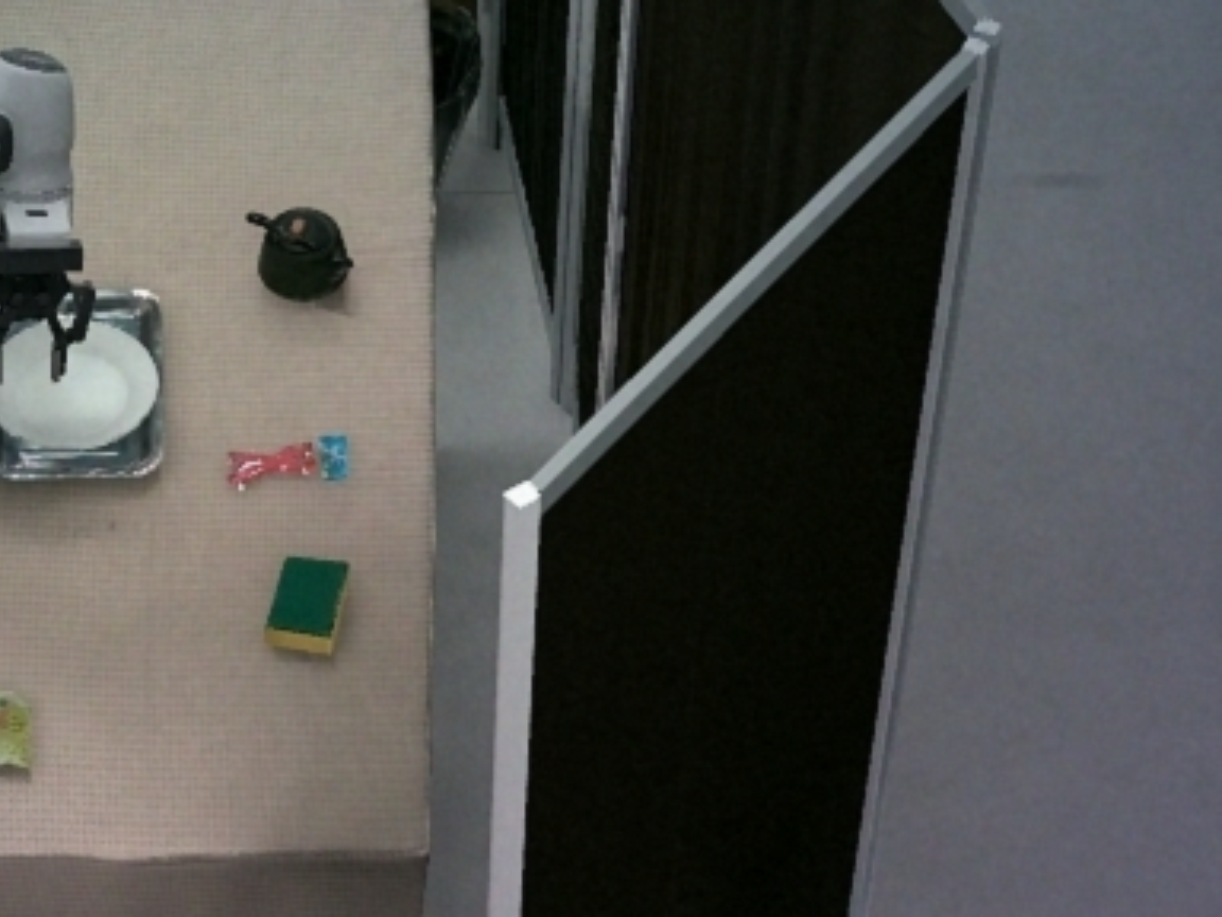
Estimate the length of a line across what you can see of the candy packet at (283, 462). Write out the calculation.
Actual size: about 12.6 cm
Edges: (226, 469), (346, 456)
Size in pixels = sqrt((346 - 226)^2 + (469 - 456)^2) = 121 px
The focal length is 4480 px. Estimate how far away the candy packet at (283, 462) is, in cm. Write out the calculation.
Depth = focal length * actual size / size in pixels = 4480 * 12.6 / 121 = 466.5 cm
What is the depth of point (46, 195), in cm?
447.6
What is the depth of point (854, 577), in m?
4.023
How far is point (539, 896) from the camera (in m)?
3.754
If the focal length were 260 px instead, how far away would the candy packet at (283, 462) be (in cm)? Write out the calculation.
Depth = focal length * actual size / size in pixels = 260 * 12.6 / 121 = 27.1 cm
